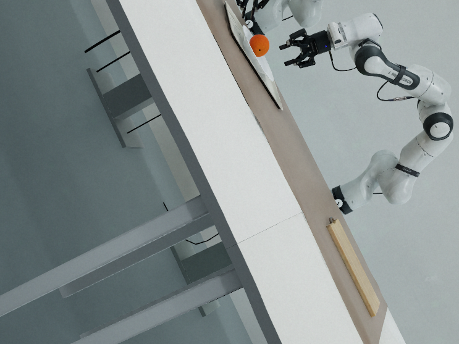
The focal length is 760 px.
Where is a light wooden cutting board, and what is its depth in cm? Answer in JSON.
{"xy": [369, 294], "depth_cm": 251.5}
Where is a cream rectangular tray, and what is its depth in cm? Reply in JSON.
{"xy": [270, 91], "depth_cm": 276.9}
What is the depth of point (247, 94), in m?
2.318
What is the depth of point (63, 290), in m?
2.313
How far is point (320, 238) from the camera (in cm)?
228.7
